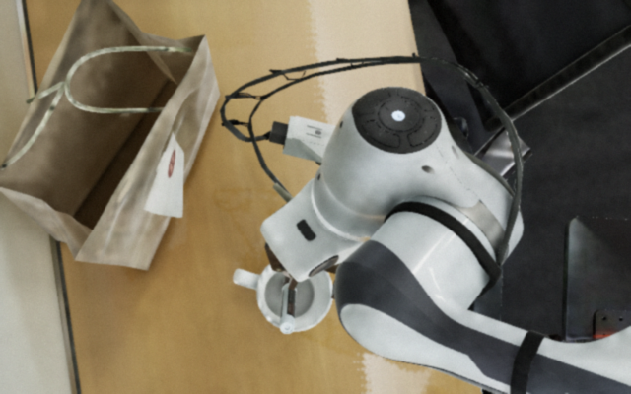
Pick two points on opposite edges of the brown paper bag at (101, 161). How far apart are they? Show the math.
True size ≈ 23.6 cm
Edges: (69, 249), (149, 33)
Size in the image = √((149 - 69)² + (249 - 33)²) = 230 px
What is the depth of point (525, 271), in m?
2.035
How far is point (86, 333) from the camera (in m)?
1.113
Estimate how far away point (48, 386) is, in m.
0.958
